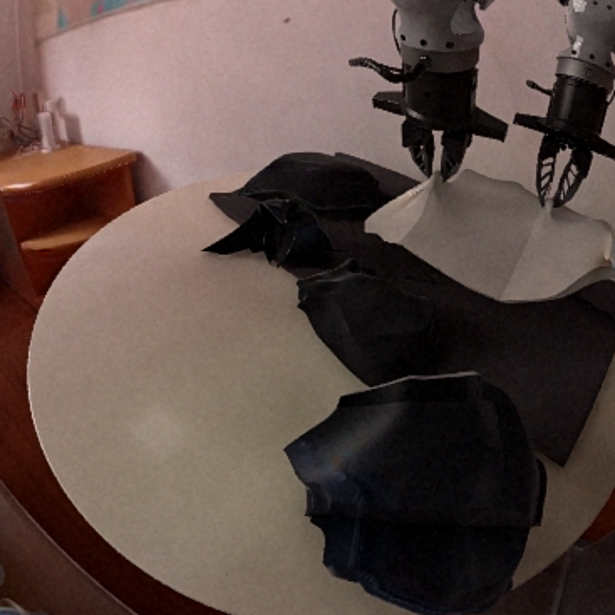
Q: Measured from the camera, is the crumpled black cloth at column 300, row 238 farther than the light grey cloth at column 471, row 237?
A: Yes.
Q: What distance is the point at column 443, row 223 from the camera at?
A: 0.413m.
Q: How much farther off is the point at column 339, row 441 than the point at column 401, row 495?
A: 0.036m.
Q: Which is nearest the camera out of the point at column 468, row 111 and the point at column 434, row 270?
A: The point at column 468, row 111.
